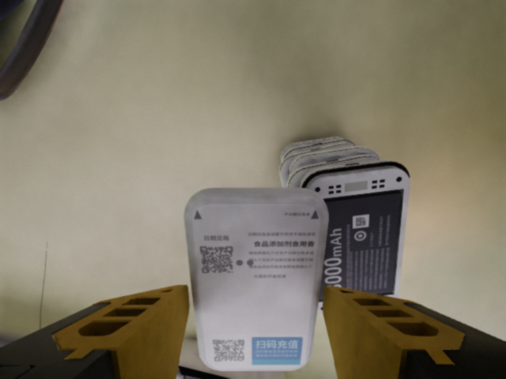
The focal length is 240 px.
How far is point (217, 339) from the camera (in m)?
0.118
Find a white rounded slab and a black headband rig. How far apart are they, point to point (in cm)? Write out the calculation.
White rounded slab: at (247, 276), depth ≈ 10.5 cm
Black headband rig: at (11, 71), depth ≈ 16.3 cm
Difference in the image plane ≈ 20.0 cm
Depth difference = 16.3 − 10.5 = 5.8 cm
Total distance = √(difference in the image plane² + depth difference²) = √(20.0² + 5.8²) = 20.8 cm
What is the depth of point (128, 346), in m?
0.056
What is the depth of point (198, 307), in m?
0.111
